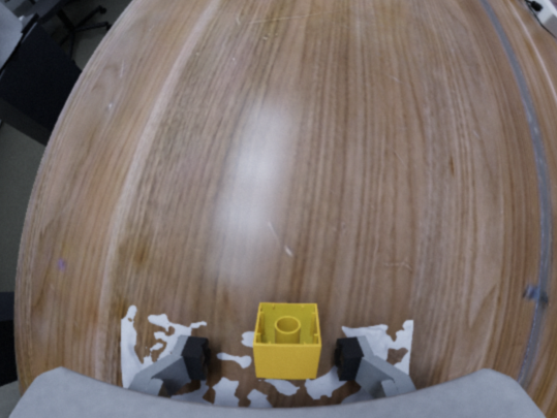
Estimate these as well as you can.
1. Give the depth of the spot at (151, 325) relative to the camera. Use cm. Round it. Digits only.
14
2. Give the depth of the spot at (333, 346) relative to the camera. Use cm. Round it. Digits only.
14
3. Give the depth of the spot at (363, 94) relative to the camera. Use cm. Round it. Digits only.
17
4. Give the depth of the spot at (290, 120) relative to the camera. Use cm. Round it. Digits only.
16
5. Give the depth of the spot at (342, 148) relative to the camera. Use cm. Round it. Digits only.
16
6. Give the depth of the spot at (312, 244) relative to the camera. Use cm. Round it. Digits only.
15
